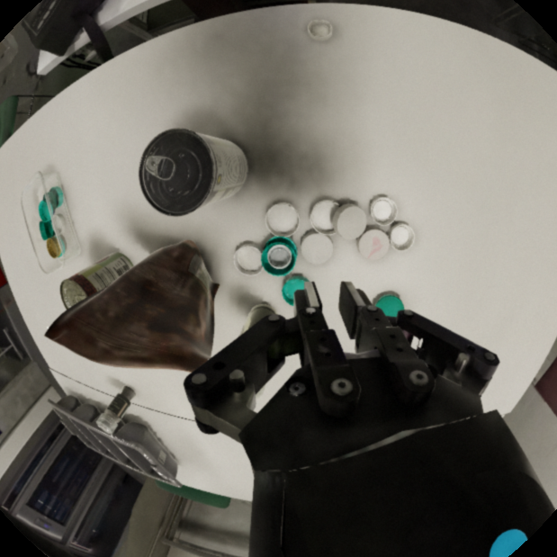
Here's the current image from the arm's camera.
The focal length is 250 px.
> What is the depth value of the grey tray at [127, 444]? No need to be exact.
Depth: 50 cm.
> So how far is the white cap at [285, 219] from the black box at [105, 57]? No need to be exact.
I get 43 cm.
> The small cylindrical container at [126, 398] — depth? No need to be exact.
48 cm or so.
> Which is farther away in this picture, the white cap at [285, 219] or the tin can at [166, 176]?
It's the white cap.
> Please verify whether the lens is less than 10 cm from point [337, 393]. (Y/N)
Y
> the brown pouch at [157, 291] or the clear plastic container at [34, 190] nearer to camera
The brown pouch is in front.
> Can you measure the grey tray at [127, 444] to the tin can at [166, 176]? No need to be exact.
roughly 71 cm
